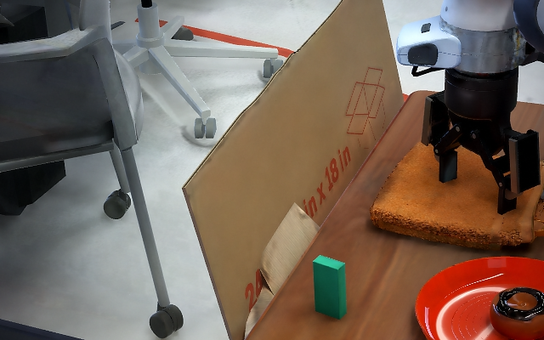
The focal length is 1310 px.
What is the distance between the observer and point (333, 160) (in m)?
1.54

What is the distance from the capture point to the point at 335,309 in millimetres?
1282

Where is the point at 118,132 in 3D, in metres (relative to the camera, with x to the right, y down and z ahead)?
(-0.270, -0.066, 2.305)

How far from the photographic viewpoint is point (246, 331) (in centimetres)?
128.8

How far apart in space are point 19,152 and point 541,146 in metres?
1.04

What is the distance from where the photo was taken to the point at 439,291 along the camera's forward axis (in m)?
1.31

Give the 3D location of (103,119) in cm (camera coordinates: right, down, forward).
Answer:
(-29.9, -9.0, 232.6)

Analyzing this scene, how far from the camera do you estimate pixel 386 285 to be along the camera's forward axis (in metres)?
1.33

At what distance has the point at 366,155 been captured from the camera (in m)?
1.64

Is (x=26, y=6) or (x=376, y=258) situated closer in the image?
(x=376, y=258)

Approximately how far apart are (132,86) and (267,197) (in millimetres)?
1124

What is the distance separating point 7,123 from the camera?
2.33 metres

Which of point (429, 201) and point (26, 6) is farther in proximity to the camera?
point (26, 6)

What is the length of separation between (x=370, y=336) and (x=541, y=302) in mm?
166

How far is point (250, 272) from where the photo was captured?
1.32m

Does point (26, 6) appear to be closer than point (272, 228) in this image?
No

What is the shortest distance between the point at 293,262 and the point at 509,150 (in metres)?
0.25
